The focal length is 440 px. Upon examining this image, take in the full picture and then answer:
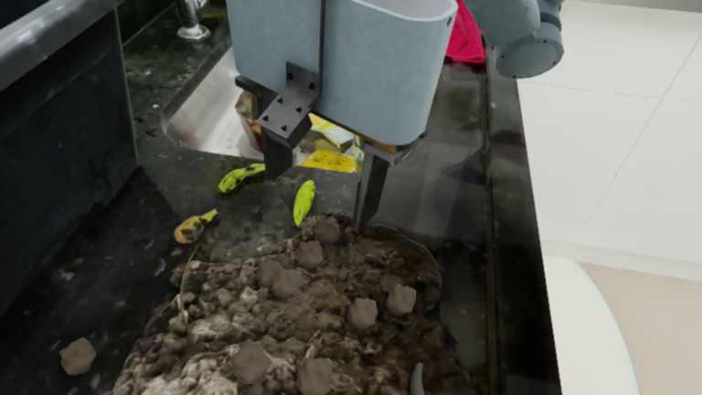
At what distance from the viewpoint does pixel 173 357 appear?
12.06 inches

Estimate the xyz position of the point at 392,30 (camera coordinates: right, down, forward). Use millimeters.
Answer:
(22, -87, 229)

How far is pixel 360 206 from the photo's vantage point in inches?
13.45

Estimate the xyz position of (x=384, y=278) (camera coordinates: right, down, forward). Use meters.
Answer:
(0.029, 0.069, 0.376)

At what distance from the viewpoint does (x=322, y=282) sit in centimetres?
37.0

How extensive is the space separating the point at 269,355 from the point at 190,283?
4.65 inches

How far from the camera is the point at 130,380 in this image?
302 millimetres

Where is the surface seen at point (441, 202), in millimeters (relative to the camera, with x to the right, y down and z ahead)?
(96, 5, 460)

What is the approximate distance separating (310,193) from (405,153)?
6.80 inches

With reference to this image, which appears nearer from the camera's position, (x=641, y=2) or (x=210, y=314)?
(x=210, y=314)

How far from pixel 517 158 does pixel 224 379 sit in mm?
370

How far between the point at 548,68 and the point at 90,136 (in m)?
0.452

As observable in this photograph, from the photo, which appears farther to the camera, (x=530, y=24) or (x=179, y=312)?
(x=530, y=24)

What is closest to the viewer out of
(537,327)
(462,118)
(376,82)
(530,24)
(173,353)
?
(376,82)

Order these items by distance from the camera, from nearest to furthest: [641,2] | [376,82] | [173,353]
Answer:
1. [376,82]
2. [173,353]
3. [641,2]

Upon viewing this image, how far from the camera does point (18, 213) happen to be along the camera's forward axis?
32.6 centimetres

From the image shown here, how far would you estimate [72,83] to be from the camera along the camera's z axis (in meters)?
0.348

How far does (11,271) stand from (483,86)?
1.863 feet

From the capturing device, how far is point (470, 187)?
477 millimetres

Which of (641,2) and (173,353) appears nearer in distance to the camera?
(173,353)

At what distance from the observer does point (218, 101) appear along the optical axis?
2.291 feet

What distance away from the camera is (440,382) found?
0.314m

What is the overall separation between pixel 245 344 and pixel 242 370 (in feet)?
0.052
